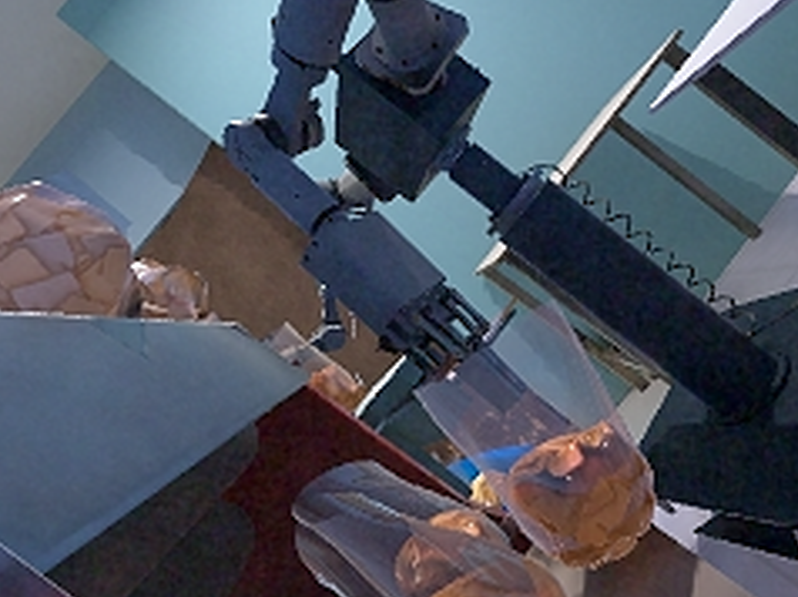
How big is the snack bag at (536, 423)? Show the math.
Real size ~ 19.1 cm
Opposite edges: (486, 349), (623, 554)
Size in pixels = sqrt((623 - 486)**2 + (554 - 349)**2) = 247 px
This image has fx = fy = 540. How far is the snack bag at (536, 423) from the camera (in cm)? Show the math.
Distance = focal length * real size / size in pixels = 540 * 19.1 / 247 = 41.8 cm
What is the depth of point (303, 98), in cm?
49.2
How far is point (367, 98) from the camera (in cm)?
94.7
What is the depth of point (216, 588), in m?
0.457
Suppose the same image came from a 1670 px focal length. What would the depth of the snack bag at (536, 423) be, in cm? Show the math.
Distance = focal length * real size / size in pixels = 1670 * 19.1 / 247 = 129.1 cm
